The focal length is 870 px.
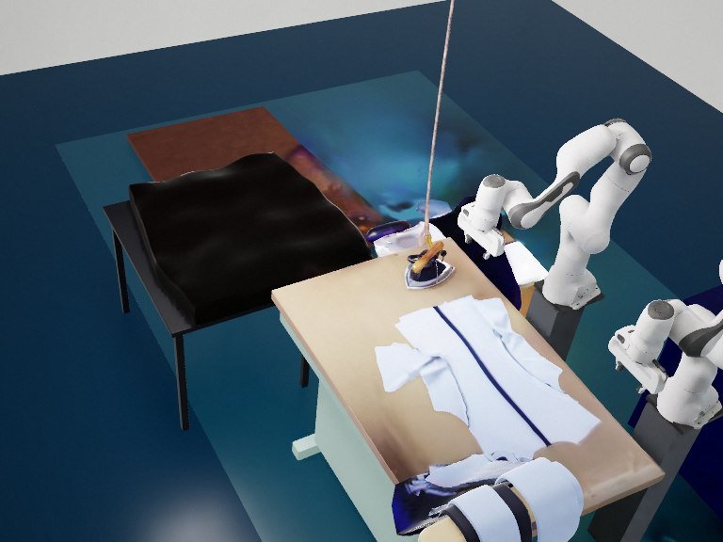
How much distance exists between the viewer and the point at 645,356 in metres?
2.413

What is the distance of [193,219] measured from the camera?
11.435 ft

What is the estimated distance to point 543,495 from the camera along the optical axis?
2.153 metres

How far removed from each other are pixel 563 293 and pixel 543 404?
1.645 feet

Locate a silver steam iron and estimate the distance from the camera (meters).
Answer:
(423, 263), 3.179 meters

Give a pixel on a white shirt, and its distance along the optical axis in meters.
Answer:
(489, 354), 2.999 meters

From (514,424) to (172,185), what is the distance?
69.02 inches

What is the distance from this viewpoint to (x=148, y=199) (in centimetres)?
356.0

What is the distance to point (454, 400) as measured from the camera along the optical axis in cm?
282.7

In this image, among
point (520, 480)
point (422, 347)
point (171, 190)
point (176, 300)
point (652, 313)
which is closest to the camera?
point (520, 480)

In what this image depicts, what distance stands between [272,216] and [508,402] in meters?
1.279

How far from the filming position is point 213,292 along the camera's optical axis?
10.444 feet

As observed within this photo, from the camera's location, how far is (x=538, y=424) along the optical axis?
2.783m

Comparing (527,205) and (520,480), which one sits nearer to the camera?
(520,480)

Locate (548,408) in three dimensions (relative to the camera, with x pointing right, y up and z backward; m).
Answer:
(0.609, -0.449, -2.837)

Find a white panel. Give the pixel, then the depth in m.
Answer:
(522,256), 3.796 m

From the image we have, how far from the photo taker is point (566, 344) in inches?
133.15

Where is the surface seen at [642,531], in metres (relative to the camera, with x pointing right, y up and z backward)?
(1.063, -0.985, -3.295)

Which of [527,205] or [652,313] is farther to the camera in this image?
[527,205]

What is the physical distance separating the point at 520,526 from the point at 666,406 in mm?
949
